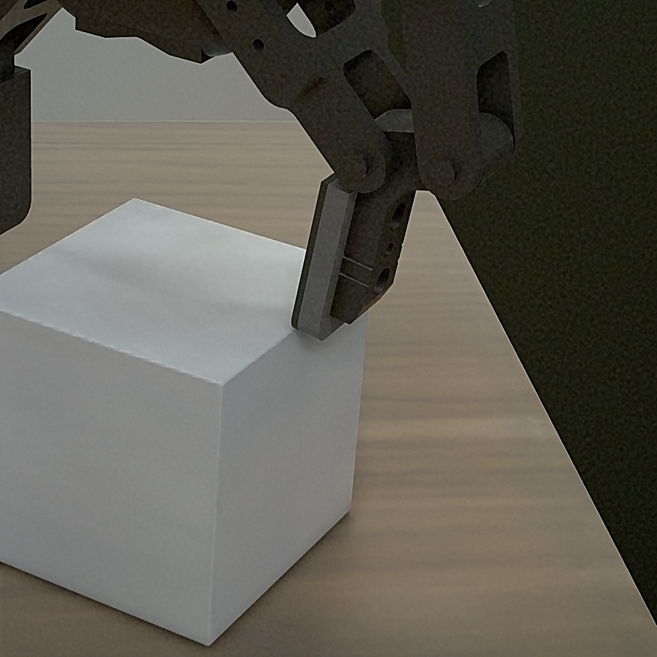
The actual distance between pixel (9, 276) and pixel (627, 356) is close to one hundred twenty-nine centimetres.
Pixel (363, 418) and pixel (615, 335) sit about one hundred seventeen centimetres from each other.
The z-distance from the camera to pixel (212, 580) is thirty-nine centimetres.
